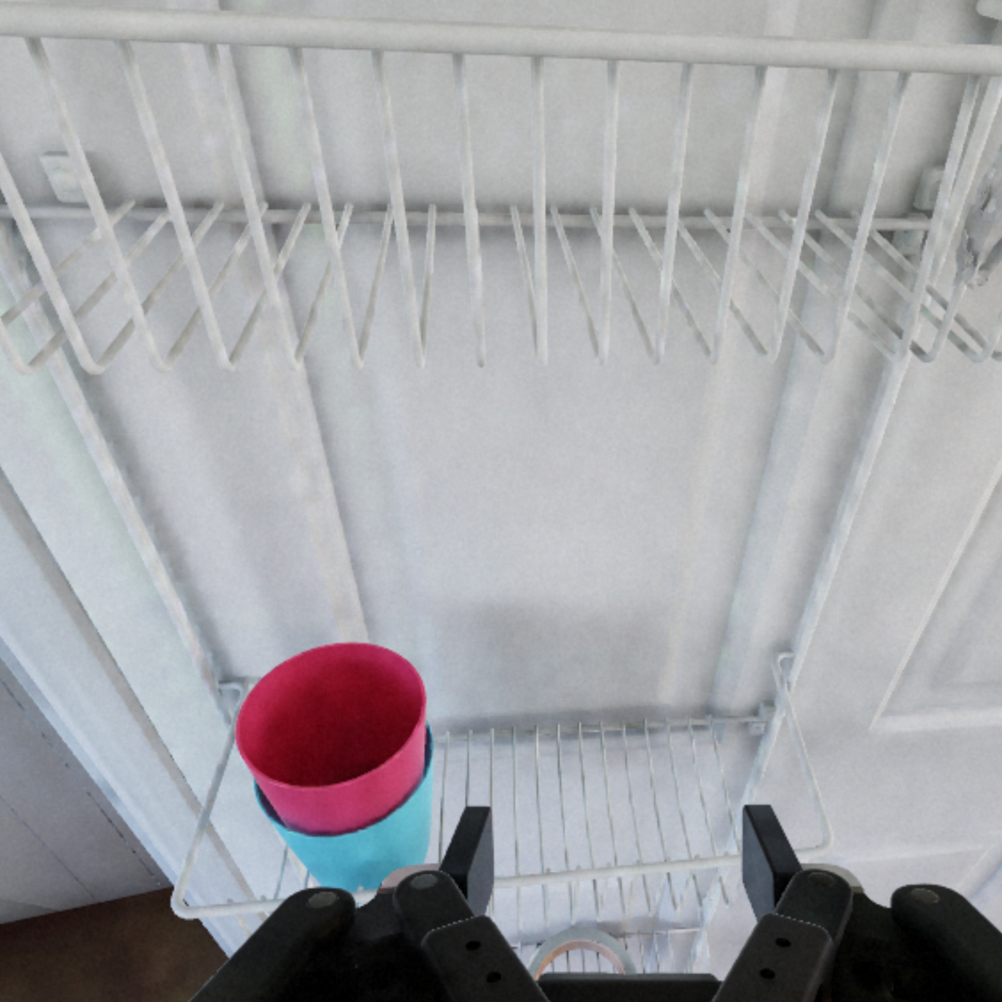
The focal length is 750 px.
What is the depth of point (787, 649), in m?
0.43
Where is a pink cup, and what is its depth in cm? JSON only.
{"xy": [334, 761], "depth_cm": 37.5}
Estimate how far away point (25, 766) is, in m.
0.88
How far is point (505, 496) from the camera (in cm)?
33.9
